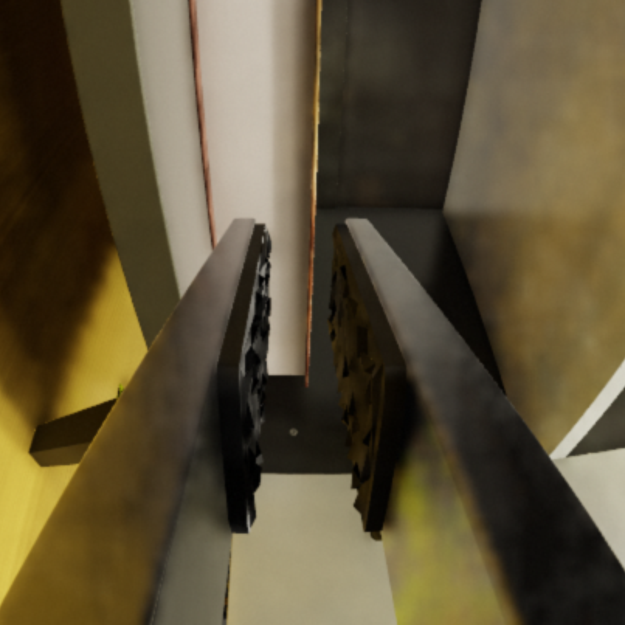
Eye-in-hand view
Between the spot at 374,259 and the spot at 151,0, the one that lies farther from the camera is the spot at 151,0.
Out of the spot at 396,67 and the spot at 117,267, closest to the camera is the spot at 396,67.
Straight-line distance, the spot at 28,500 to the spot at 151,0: 12 inches.
